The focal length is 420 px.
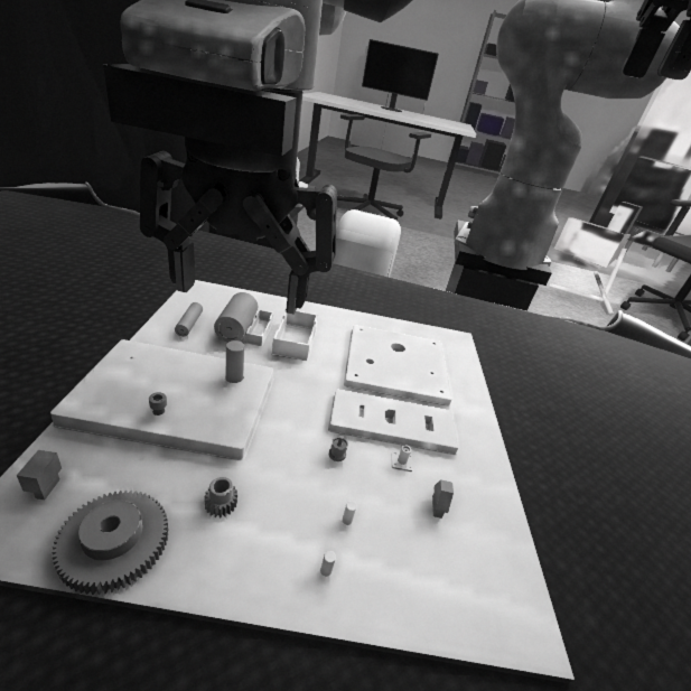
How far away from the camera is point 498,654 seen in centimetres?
25.2

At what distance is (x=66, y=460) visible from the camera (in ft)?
1.015

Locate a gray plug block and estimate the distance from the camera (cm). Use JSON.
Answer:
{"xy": [30, 478], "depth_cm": 26.7}

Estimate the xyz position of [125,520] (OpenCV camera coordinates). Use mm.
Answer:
(-134, 107, 260)

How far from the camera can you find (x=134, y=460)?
319 mm

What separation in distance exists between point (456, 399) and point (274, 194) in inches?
10.85

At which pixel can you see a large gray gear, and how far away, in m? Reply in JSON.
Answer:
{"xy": [87, 540], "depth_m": 0.247}

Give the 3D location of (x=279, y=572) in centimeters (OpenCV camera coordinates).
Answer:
(-4.2, 14.4, 27.0)

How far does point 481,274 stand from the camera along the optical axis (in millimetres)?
779

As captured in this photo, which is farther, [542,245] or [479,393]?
[542,245]

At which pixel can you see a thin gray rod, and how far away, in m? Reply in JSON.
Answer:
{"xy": [179, 328], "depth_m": 0.447}

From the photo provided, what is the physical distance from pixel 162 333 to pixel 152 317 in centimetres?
3.4

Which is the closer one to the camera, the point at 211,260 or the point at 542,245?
the point at 211,260

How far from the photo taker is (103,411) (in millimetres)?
335

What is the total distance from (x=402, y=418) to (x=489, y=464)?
8.6 cm

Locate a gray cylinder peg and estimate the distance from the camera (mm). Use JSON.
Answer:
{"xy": [235, 365], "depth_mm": 377}

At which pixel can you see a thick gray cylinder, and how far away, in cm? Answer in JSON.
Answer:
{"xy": [231, 324], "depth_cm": 44.5}

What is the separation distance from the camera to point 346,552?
288 millimetres

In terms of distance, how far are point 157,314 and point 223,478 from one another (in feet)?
0.846

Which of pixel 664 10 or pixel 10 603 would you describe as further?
pixel 664 10

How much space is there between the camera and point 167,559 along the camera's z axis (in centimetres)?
26.5

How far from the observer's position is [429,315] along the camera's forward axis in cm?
60.1
